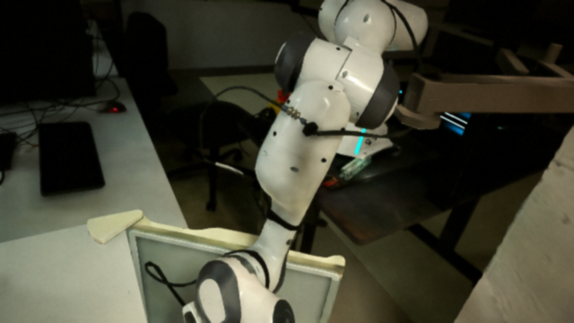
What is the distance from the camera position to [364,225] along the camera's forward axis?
78.4 cm

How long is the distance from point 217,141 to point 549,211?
59.42 inches

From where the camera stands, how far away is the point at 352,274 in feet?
5.907

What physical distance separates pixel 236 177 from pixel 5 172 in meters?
1.423

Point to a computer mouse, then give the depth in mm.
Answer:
(105, 108), 1459 mm

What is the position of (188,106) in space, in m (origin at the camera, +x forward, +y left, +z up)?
(2.161, 0.598, 0.336)

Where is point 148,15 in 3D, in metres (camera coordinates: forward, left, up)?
(1.875, 0.732, 0.770)

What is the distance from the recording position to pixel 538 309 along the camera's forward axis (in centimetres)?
74.0

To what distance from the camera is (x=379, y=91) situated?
55.9 cm

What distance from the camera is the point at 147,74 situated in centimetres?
202.1

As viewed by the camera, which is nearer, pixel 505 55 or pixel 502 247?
pixel 505 55

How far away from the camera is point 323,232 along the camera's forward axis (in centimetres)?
203.9

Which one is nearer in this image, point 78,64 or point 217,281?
point 217,281

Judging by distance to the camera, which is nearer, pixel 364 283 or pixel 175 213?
pixel 175 213

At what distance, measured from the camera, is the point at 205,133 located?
1.903m

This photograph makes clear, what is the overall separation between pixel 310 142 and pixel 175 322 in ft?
2.357

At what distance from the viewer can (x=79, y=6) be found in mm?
1402

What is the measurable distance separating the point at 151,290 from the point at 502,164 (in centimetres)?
109.6

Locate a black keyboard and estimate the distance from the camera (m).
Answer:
[73,171], 1.089 m
